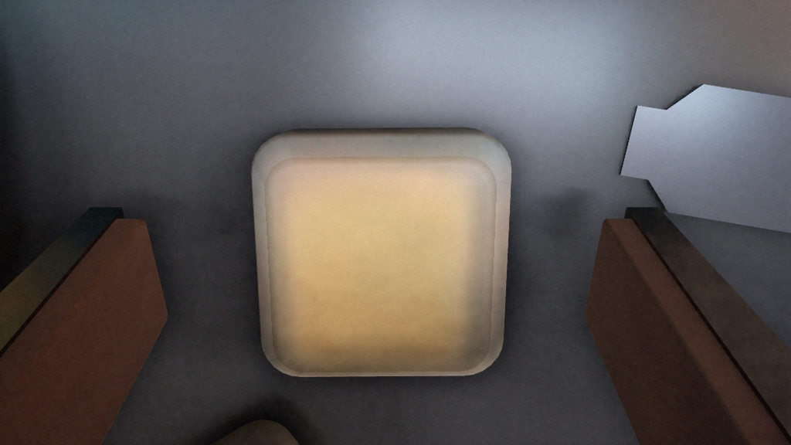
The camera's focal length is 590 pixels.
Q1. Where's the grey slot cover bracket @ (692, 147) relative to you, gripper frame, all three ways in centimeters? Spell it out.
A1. four centimetres to the right, then one centimetre up, then two centimetres forward

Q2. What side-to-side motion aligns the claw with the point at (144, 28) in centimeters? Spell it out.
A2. three centimetres to the left

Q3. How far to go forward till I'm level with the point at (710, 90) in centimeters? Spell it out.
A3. two centimetres

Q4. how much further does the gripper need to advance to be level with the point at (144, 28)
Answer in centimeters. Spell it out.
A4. two centimetres

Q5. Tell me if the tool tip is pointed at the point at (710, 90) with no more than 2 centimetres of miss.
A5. no

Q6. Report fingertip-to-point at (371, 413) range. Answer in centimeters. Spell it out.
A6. three centimetres

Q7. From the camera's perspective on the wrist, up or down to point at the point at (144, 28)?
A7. up

